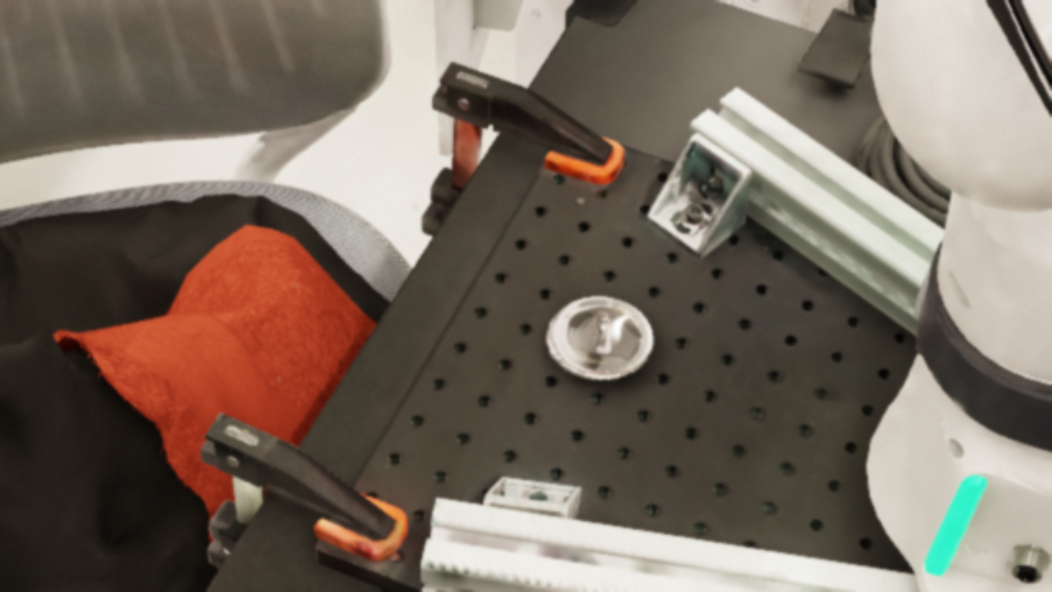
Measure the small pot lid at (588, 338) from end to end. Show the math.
True size ≈ 5.4 cm
Edges: (545, 338), (652, 338)
Apparent size = 652 - 545 = 107 px
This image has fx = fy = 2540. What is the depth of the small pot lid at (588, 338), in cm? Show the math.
Depth = focal length × true size / apparent size = 2540 × 5.4 / 107 = 128.2 cm
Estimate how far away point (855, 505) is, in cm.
123.9
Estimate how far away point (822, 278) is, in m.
1.330
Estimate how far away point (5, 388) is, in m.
1.269
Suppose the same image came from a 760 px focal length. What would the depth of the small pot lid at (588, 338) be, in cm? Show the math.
Depth = focal length × true size / apparent size = 760 × 5.4 / 107 = 38.4 cm
